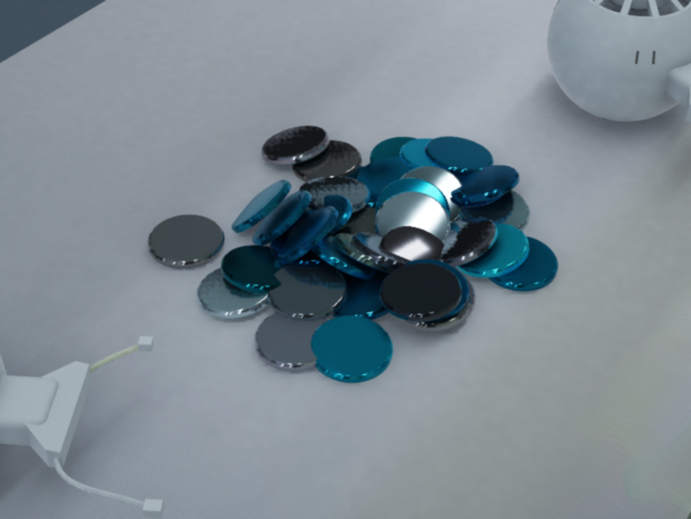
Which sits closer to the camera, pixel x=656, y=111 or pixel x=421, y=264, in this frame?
pixel x=421, y=264
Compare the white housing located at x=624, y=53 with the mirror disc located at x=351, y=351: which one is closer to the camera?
mirror disc
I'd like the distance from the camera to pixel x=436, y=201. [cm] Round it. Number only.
44
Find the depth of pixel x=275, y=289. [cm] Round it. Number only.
41
